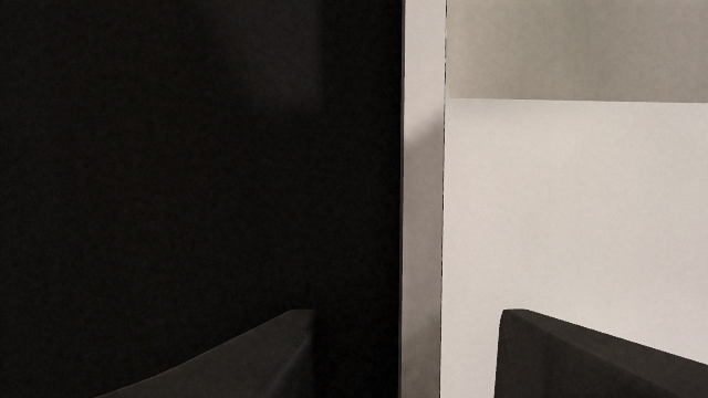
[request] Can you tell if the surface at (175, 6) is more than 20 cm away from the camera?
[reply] Nope.
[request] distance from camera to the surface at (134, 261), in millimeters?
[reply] 90
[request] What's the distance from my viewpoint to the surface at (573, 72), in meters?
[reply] 0.100
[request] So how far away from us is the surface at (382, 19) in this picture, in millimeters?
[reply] 74
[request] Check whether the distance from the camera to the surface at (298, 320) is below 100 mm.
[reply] Yep.
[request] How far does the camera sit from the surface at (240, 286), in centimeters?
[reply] 8.4
